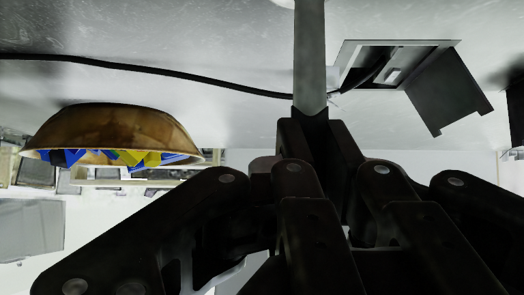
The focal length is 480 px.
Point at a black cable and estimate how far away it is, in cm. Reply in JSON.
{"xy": [207, 80], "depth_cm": 61.4}
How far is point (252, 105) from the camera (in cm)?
86.9
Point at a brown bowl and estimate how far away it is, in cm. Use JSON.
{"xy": [166, 133], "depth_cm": 85.9}
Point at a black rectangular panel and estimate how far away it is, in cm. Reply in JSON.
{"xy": [456, 89], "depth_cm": 58.6}
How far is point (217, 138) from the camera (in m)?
1.284
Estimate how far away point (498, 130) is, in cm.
108.8
